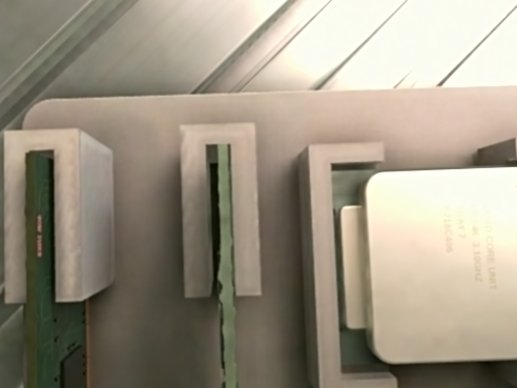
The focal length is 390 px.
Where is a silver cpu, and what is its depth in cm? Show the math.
Position in the image: (447, 235)
Endpoints: (445, 167), (452, 361)
Apparent size = sqrt((452 - 445)^2 + (361 - 167)^2) = 194 px
Real size: about 4.3 cm
Depth = focal length * real size / apparent size = 390 * 4.3 / 194 = 8.6 cm
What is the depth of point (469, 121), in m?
0.104
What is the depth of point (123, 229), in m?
0.103
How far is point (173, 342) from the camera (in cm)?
10.1
